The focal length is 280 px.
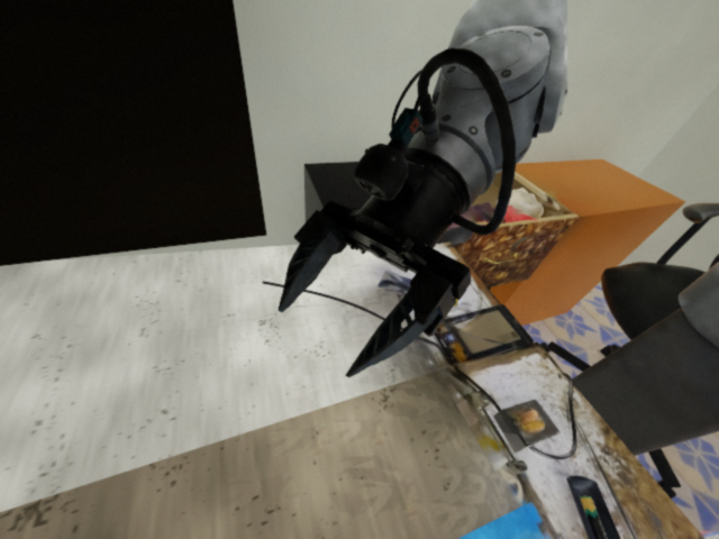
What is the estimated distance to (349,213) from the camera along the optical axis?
0.239 m

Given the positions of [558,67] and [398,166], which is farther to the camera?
[558,67]

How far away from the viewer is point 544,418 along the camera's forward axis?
0.334 metres

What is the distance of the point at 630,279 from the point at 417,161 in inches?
43.63

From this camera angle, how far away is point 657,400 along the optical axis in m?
0.377

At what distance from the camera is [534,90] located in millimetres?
215

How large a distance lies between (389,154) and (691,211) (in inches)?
45.74

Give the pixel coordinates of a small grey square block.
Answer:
(517,425)

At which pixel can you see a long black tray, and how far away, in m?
(578, 483), 0.306 m

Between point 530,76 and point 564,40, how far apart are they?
0.068 m

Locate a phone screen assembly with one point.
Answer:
[485, 338]

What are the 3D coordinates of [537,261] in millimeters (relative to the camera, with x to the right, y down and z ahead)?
(595, -28, 945)

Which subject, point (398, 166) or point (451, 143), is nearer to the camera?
point (398, 166)

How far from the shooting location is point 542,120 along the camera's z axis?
23.4 cm

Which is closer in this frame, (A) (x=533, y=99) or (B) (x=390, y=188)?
(B) (x=390, y=188)

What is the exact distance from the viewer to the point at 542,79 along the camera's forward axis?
215mm

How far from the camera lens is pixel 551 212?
89.4cm

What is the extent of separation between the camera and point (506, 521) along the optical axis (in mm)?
273

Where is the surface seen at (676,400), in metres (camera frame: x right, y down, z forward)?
(0.402, 0.166, 0.358)

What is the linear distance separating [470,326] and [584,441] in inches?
7.23
